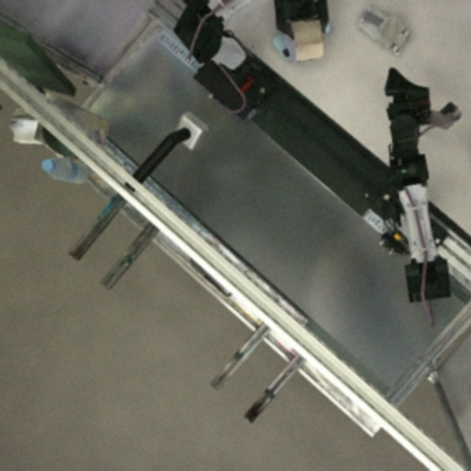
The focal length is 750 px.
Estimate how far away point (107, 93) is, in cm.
208.9
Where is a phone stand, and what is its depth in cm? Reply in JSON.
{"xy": [377, 20], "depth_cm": 194.4}
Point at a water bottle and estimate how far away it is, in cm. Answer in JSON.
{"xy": [71, 168], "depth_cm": 197.2}
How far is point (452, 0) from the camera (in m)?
1.965
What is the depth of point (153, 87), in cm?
207.1
